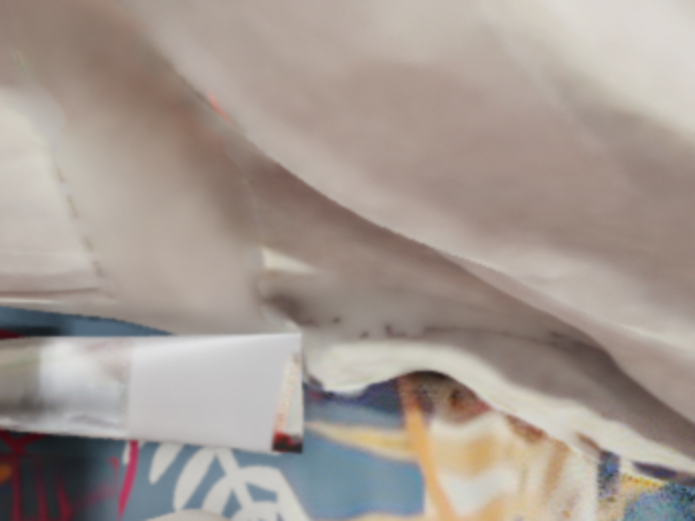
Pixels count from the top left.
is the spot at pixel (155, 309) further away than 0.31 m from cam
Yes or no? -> no
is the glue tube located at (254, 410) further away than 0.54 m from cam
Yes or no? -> no
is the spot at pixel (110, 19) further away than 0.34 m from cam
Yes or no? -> no
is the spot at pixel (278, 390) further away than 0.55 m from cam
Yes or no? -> no
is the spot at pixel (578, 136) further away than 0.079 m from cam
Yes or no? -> yes
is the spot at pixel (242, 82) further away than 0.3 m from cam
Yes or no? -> no
